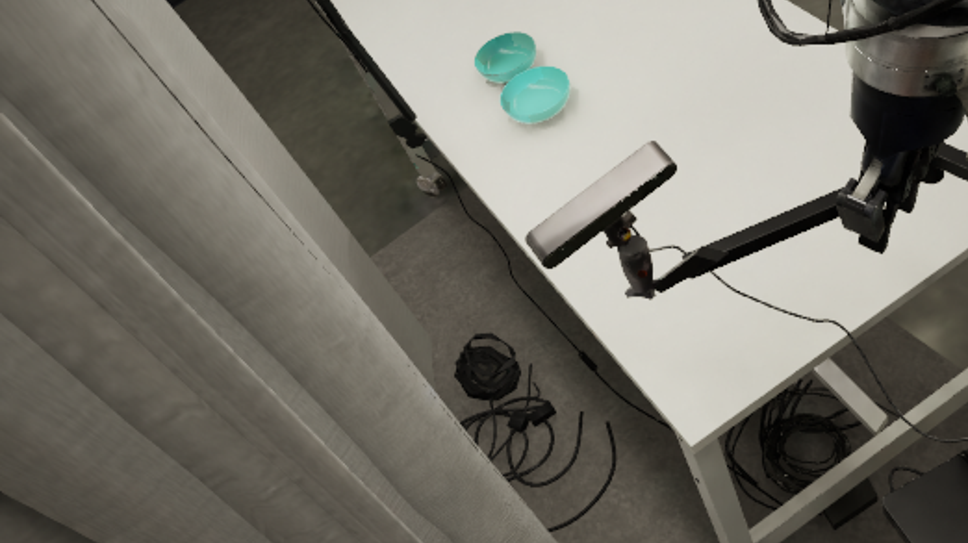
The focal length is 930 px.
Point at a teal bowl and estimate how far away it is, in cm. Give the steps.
Pixel: (542, 102)
Endpoints: (504, 111), (569, 78)
Size in pixels = √((569 − 504)² + (111 − 78)²) = 73 px
Physical size ≈ 15.0 cm
Depth = focal length × physical size ÷ size in pixels = 930 × 15.0 ÷ 73 = 191.1 cm
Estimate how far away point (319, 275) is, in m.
0.385
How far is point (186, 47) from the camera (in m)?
1.710
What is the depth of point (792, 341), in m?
1.432
